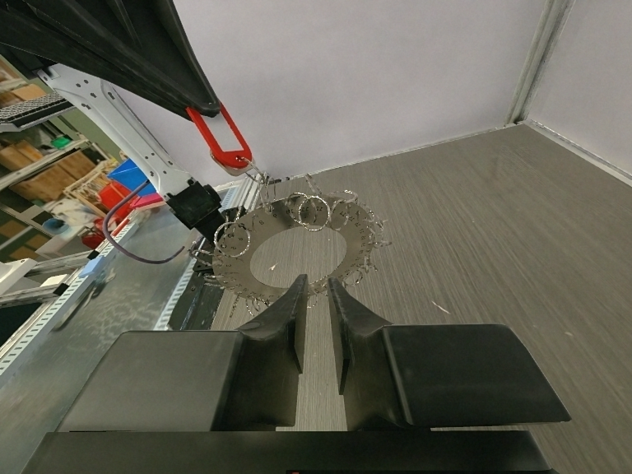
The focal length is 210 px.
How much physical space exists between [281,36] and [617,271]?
0.703 metres

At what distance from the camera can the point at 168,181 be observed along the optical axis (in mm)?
355

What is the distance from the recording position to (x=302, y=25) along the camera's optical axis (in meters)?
0.451

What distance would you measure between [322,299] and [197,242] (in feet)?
1.321

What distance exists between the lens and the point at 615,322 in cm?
22.5

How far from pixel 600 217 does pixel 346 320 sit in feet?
1.532

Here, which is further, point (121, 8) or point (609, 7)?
point (609, 7)

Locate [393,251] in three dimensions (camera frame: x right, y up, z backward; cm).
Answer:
(13.7, -2.5, -36.2)

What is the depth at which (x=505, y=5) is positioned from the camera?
16.51 inches

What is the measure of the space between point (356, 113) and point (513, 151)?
375 millimetres

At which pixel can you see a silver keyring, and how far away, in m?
(241, 279), 0.177 m

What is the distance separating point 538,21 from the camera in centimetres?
43.5

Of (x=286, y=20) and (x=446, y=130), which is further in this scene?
(x=446, y=130)

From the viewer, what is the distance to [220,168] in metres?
0.716

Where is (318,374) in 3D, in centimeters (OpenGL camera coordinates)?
(0.3, -18.2, -27.1)

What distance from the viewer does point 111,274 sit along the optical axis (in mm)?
564

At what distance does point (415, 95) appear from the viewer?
0.538 metres

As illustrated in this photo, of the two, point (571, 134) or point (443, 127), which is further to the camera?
point (443, 127)
